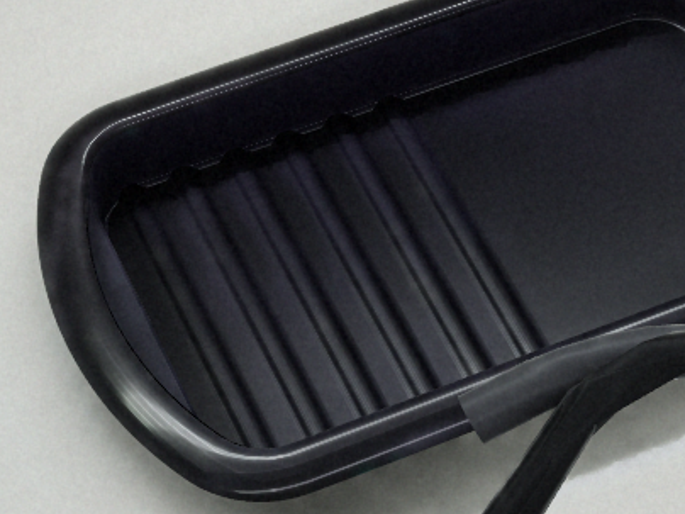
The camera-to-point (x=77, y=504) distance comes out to 84 cm.
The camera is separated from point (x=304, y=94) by 90 cm.
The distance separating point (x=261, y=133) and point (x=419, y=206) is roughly 6 cm.
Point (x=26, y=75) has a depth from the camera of 93 cm.
